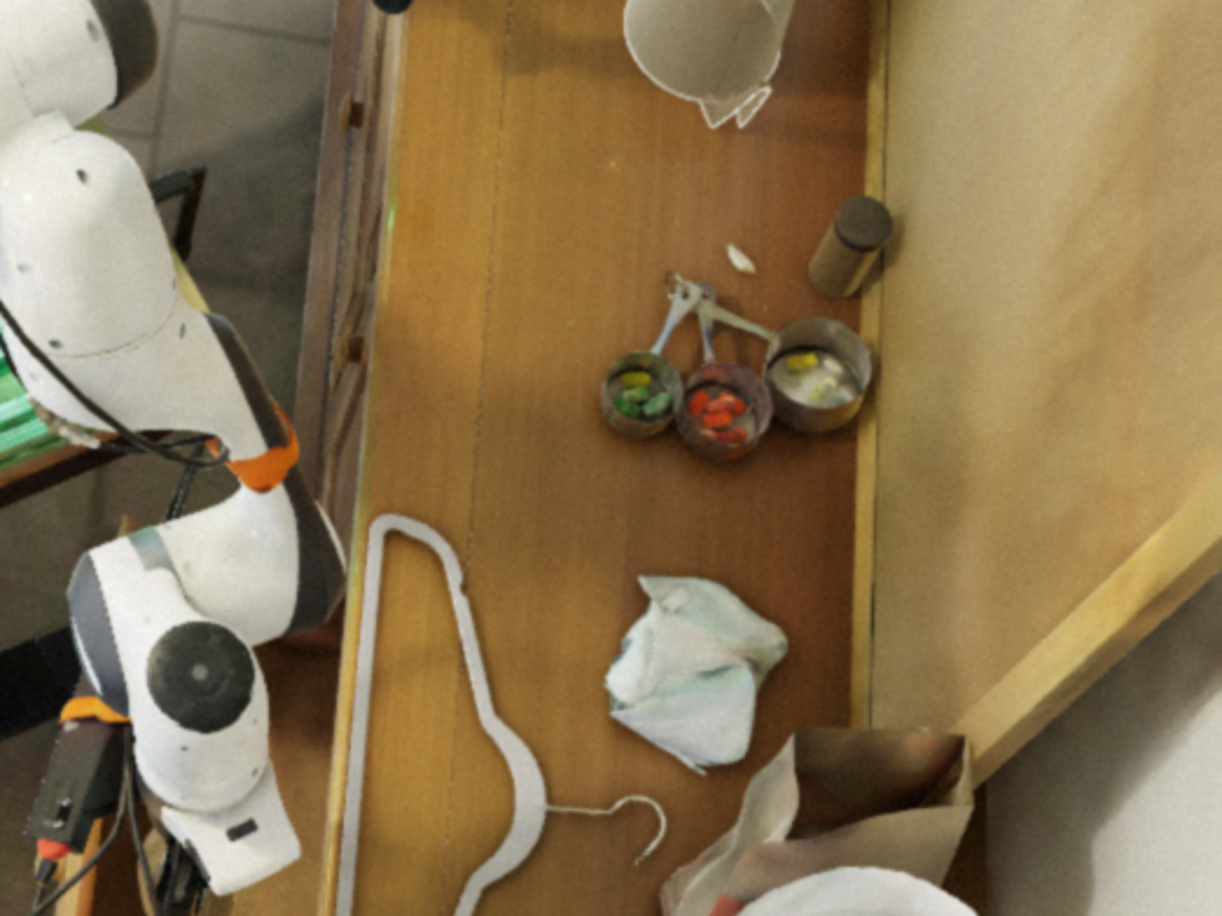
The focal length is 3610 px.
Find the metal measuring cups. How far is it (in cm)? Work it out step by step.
Position in the image: (839, 335)
Endpoints: (642, 350), (854, 413)
Size in the image = √((854 − 642)² + (413 − 350)²) = 221 px
Real size ≈ 17.4 cm
Depth = focal length × real size / size in the image = 3610 × 17.4 / 221 = 284.2 cm
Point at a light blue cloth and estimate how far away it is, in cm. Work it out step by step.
Position in the image: (681, 643)
Endpoints: (621, 643), (754, 696)
Size in the image = √((754 − 621)² + (696 − 643)²) = 143 px
Real size ≈ 11.0 cm
Depth = focal length × real size / size in the image = 3610 × 11.0 / 143 = 277.7 cm
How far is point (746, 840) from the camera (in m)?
2.511
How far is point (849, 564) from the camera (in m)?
2.801
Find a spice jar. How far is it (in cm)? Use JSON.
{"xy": [832, 279], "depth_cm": 287.2}
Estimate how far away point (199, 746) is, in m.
2.279
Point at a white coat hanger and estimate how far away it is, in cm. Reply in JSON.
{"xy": [526, 781], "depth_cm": 267.1}
